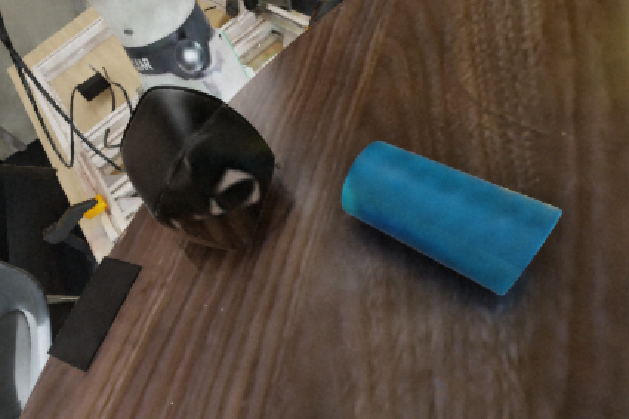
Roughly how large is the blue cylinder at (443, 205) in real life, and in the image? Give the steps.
True size ≈ 5.9 cm
Edge pixels: (355, 158), (534, 254)
Size in the image = sqrt((534 - 355)^2 + (254 - 158)^2) = 203 px
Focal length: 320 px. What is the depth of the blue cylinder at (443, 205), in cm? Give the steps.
Distance = focal length * true size / size in the image = 320 * 5.9 / 203 = 9.3 cm
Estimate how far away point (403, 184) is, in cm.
10.2
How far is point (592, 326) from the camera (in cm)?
9.6
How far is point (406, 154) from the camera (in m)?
0.108
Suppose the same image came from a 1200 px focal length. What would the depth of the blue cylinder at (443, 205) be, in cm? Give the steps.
Distance = focal length * true size / size in the image = 1200 * 5.9 / 203 = 34.9 cm
